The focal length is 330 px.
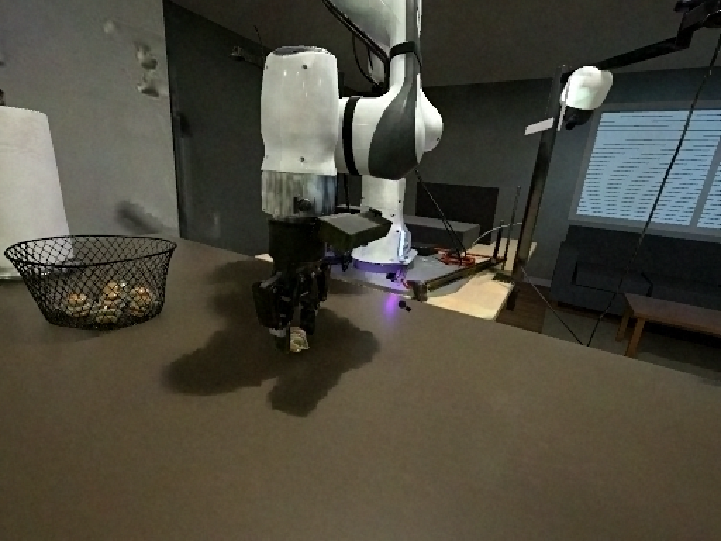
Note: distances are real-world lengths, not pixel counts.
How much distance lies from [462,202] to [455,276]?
0.719 meters

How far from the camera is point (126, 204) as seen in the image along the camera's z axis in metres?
1.521

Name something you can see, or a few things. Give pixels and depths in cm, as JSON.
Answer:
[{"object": "packaged snack", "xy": [106, 306], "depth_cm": 46.9}]

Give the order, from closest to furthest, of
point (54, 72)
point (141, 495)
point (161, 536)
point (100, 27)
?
point (161, 536) < point (141, 495) < point (54, 72) < point (100, 27)

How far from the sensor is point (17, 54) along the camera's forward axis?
1.143m

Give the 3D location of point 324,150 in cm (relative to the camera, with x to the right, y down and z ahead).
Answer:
(-4.0, -13.3, 36.1)

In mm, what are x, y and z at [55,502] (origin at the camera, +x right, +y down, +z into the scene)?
(-217, 165, 232)

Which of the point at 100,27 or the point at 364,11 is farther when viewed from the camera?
the point at 100,27

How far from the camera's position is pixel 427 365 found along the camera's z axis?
0.442 meters

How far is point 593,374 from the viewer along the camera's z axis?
0.453m

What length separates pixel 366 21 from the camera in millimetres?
450

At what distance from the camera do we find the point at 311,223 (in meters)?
0.382

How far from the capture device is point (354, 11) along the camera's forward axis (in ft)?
1.467

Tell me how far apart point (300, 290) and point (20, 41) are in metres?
1.571

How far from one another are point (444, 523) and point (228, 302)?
0.486 metres

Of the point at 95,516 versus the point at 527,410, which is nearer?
the point at 95,516

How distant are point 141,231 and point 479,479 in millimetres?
1812

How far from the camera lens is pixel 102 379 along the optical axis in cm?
36.3
